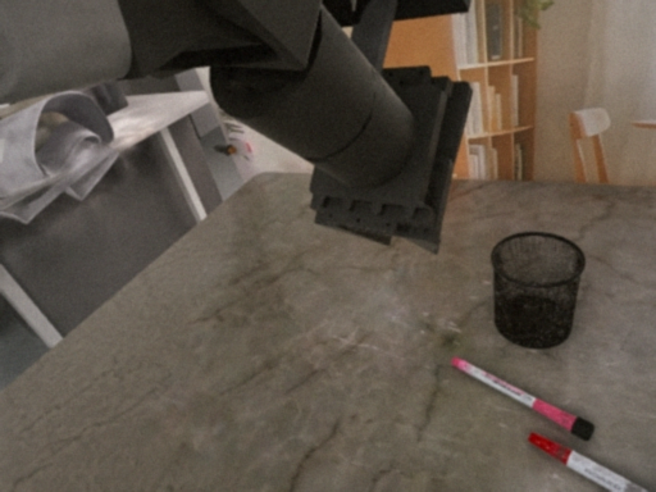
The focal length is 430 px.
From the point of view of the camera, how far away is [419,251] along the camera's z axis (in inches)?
25.82

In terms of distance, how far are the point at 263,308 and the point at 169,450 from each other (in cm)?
22.1

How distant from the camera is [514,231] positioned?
2.117 ft

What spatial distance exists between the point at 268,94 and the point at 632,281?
1.763 ft

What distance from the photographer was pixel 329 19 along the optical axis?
0.538 ft

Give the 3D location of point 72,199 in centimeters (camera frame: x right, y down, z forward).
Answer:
(-95.9, -17.5, 161.5)

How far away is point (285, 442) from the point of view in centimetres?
45.0

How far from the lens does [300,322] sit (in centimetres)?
59.0

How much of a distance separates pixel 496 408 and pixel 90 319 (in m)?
0.620

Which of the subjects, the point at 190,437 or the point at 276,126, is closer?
the point at 276,126

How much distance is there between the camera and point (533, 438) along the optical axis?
38.7 cm

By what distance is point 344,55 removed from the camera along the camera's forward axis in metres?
0.170

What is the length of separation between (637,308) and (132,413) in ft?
1.986

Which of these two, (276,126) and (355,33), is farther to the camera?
(355,33)

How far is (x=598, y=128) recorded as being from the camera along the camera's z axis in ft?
2.074

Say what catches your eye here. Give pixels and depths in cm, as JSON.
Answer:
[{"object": "black mesh pen cup", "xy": [557, 332], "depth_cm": 46.1}, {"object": "white marker", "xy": [600, 478], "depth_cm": 35.0}]

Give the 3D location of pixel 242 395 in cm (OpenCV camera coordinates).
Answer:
(-10.1, 17.7, 51.1)

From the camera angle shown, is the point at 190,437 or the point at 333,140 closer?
the point at 333,140
